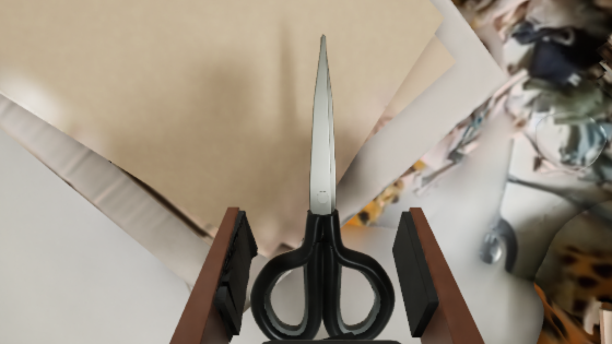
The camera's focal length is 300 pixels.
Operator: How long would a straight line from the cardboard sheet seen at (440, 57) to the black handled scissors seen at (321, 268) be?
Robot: 5.3 in
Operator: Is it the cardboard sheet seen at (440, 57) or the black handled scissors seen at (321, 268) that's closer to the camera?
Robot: the black handled scissors
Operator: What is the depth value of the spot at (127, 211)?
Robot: 7.5 in
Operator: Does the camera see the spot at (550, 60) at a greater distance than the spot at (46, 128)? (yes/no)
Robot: yes
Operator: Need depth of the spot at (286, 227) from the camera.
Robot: 7.3 in
